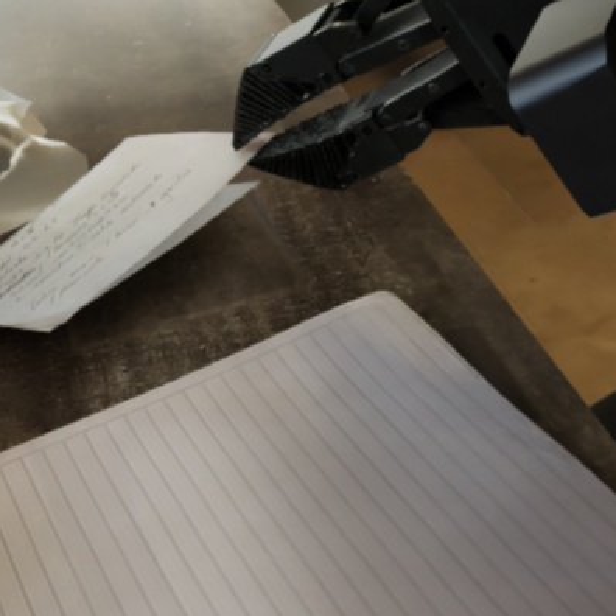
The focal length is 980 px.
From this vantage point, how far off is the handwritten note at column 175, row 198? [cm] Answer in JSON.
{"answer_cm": 43}
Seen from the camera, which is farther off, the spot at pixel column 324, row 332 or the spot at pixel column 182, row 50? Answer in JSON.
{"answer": "spot at pixel column 182, row 50"}
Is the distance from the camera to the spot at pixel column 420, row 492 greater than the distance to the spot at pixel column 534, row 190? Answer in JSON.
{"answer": false}
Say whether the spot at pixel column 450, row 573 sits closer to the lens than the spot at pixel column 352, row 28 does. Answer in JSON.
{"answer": true}
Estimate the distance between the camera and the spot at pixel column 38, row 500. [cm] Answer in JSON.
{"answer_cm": 33}
